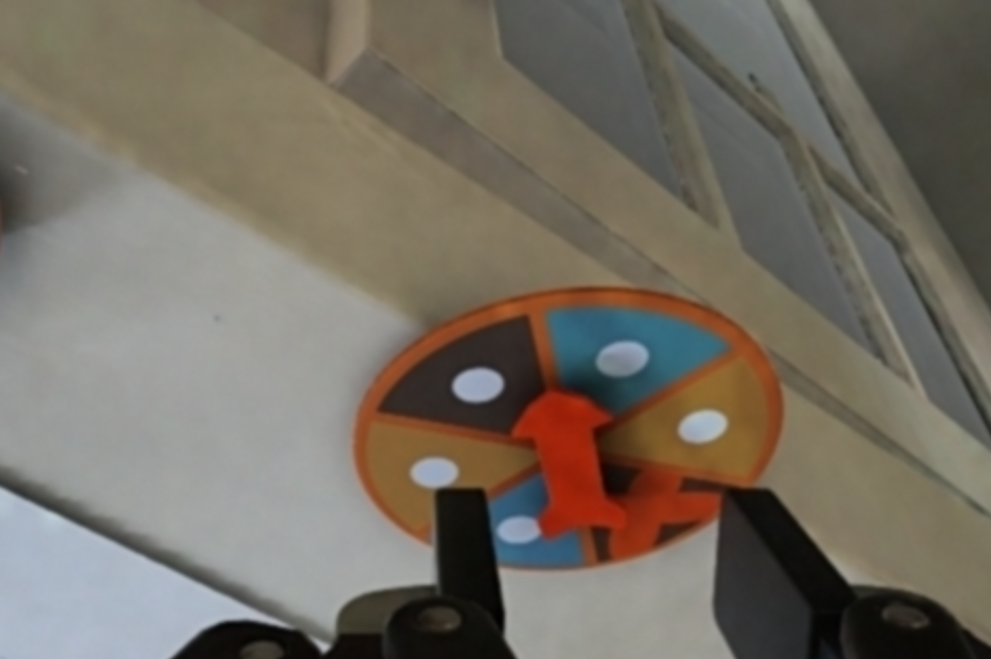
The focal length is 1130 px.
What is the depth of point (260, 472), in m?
0.26
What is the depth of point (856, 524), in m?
0.32
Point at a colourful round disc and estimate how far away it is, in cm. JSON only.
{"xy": [522, 381], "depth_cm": 24.0}
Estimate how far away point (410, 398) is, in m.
0.24
